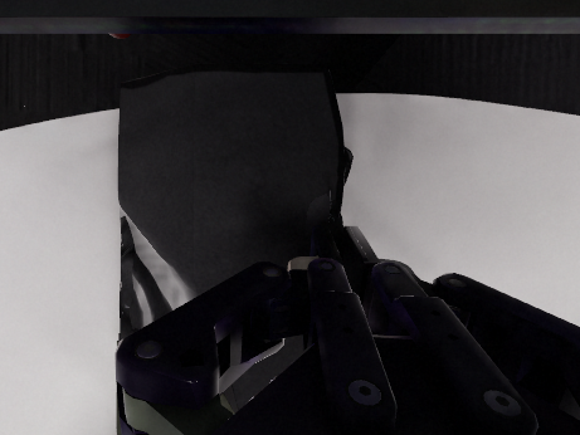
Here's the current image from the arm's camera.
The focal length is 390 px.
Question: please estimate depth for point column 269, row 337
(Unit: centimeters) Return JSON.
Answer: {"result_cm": 12.2}

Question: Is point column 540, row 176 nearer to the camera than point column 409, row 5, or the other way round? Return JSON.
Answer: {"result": "point column 409, row 5"}

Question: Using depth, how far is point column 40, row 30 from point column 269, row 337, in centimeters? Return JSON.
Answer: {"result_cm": 16.0}

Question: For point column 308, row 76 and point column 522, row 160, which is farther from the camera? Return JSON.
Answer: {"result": "point column 522, row 160"}

